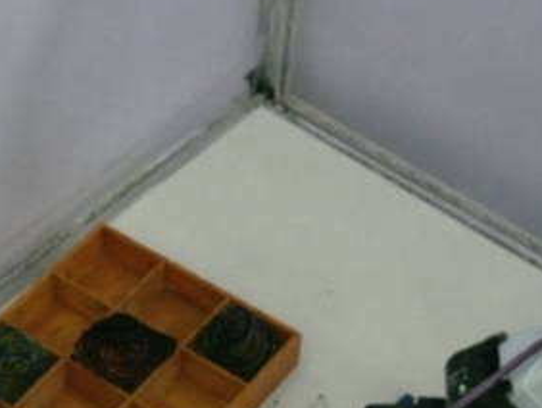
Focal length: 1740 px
Q1. How far is the point at <321, 0> from me, looking through this camera?
A: 3.21 metres B: 2.05 metres C: 1.30 metres D: 0.83 metres
A1. B

Q2. Let me know the depth of the point at <385, 133>.
A: 1.03 metres B: 0.50 metres C: 2.10 metres D: 0.25 metres
A2. C

Q3. What's the distance from my viewpoint to the point at <37, 106>?
A: 1.78 metres B: 0.85 metres C: 0.41 metres D: 3.73 metres
A3. A

Q4. How far from the camera would you say the point at <262, 374> is?
A: 3.20 metres B: 1.74 metres
A4. B

Q5. Taking 3.4 metres as the threshold, is the point at <275, 179> beyond it from the camera?
A: No B: Yes
A5. A

Q6. the depth at the point at <320, 251>?
A: 3.39 metres B: 1.93 metres
A6. B

Q7. What is the depth value of the point at <327, 337>?
A: 3.79 metres B: 1.84 metres C: 2.64 metres
A7. B

